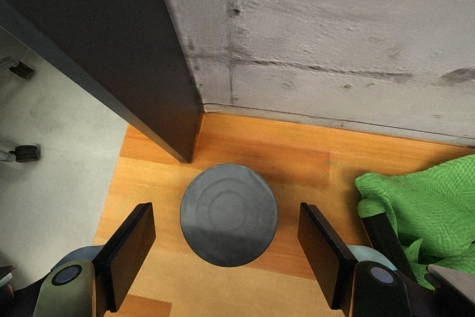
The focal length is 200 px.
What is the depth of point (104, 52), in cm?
5.0
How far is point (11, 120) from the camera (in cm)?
79.8
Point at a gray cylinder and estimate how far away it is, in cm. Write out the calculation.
Position in the image: (220, 203)
Edges: (193, 179), (264, 251)
Apparent size = √((264 − 193)² + (251 − 179)²) = 101 px
Real size ≈ 4.2 cm
Depth = focal length × real size / apparent size = 200 × 4.2 / 101 = 8.3 cm
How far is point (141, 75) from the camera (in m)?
0.068
